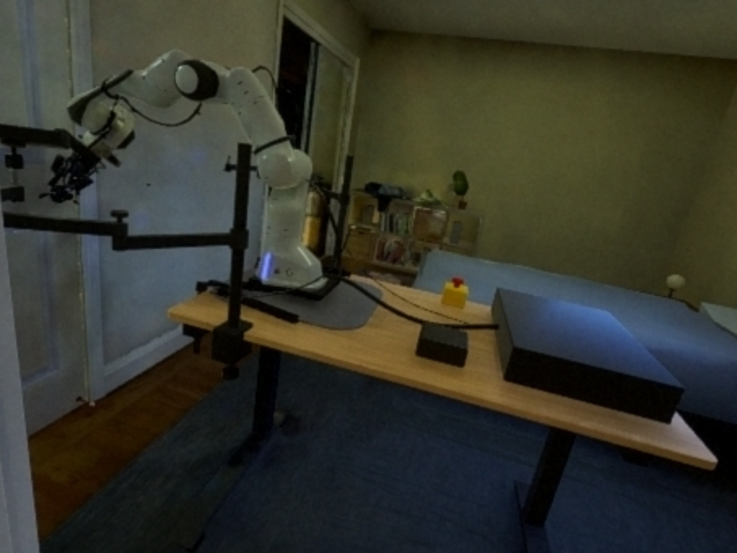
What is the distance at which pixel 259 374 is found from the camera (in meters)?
1.510

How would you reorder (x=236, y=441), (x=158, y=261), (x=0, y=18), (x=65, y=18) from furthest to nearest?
(x=158, y=261)
(x=236, y=441)
(x=65, y=18)
(x=0, y=18)

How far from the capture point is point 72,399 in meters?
1.641

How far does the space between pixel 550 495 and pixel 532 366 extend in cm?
73.9

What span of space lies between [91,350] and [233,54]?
5.344 feet

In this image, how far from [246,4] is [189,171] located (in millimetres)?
989

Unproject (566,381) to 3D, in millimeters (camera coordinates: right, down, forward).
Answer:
(441, 231, 893)

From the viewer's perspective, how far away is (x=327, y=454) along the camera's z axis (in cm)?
164.9

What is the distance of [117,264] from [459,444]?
5.584ft

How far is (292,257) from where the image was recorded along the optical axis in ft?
3.821

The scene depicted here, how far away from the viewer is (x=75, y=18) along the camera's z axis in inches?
50.25

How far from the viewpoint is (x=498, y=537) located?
1.411 m

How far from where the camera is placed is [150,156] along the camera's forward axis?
67.79 inches

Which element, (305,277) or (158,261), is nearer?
(305,277)

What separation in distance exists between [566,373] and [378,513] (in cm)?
91.4

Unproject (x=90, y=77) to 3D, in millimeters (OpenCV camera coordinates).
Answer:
(-980, -706, 1366)

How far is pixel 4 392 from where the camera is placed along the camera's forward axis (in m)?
0.370

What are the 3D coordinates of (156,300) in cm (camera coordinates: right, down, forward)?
(-105.3, 11.3, 197.3)

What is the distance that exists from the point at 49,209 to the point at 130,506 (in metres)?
1.038

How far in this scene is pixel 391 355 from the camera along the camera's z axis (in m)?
0.956

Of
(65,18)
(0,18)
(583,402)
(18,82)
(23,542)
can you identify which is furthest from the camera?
(65,18)

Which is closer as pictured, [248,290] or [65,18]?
[248,290]
